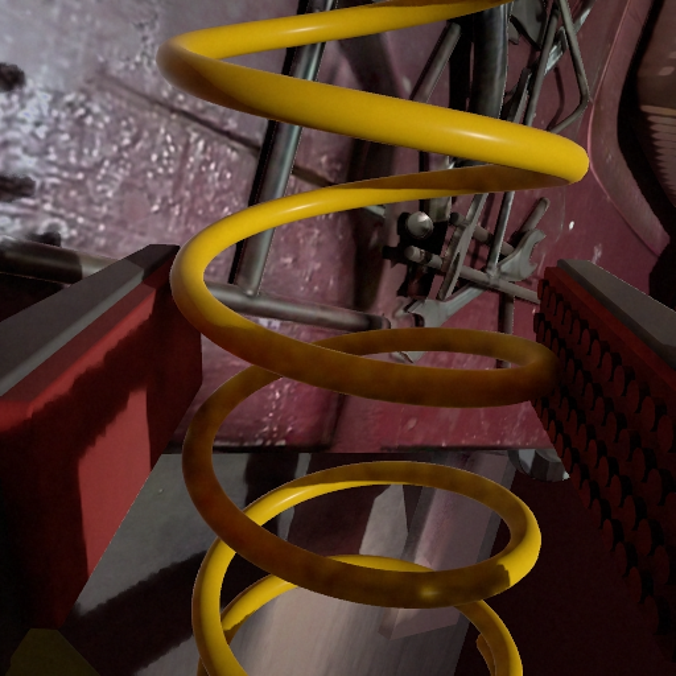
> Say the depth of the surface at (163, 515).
About 1.62 metres.
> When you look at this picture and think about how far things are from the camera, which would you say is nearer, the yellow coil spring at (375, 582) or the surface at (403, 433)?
The yellow coil spring at (375, 582).
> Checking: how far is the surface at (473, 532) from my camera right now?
About 1.52 metres.
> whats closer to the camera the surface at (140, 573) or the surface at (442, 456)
The surface at (442, 456).
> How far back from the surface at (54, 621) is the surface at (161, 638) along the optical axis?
About 1.67 metres.
